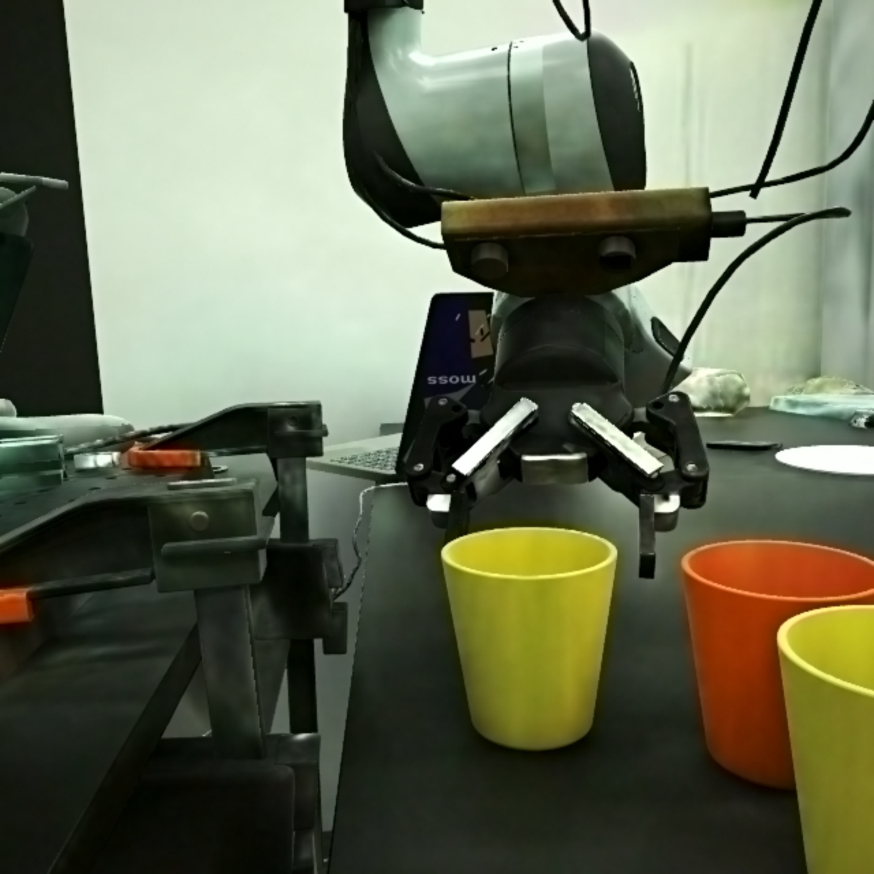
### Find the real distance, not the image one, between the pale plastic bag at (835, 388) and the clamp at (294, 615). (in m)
approx 1.228 m

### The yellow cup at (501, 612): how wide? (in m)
0.065 m, roughly.

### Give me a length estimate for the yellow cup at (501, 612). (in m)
0.104 m.

